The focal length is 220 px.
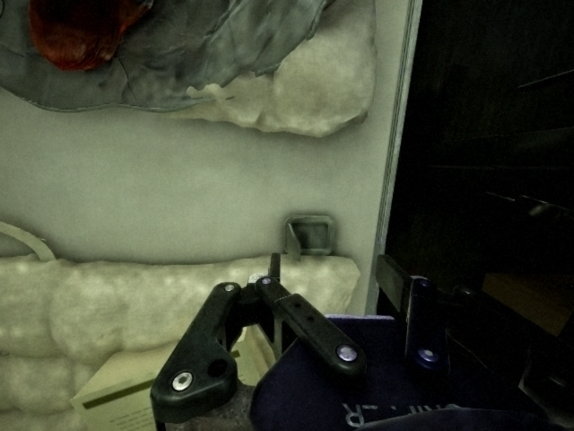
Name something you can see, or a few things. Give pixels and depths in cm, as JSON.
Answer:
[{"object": "cream cushion", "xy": [275, 102], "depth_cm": 16.3}, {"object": "small square tray", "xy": [308, 240], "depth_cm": 23.4}]

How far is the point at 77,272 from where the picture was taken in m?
0.215

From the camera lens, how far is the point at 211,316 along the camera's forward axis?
0.089m

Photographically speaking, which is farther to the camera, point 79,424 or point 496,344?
point 79,424

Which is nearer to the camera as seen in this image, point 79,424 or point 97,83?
point 97,83

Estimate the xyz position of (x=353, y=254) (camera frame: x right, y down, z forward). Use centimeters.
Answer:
(7.4, 4.3, 24.1)

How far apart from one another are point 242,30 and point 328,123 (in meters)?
0.080

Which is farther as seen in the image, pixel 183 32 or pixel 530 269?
pixel 530 269

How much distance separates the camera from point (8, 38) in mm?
139

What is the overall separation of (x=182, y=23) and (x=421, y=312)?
204 millimetres

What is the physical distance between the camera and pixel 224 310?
3.69 inches

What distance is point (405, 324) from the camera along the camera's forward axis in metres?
0.090

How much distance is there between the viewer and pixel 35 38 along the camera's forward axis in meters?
0.117

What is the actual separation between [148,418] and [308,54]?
29.7 cm

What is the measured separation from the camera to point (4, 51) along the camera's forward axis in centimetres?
14.7

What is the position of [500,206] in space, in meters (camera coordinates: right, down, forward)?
(0.966, -0.043, 0.984)

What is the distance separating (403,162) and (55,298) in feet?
3.528

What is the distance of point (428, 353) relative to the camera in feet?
0.224
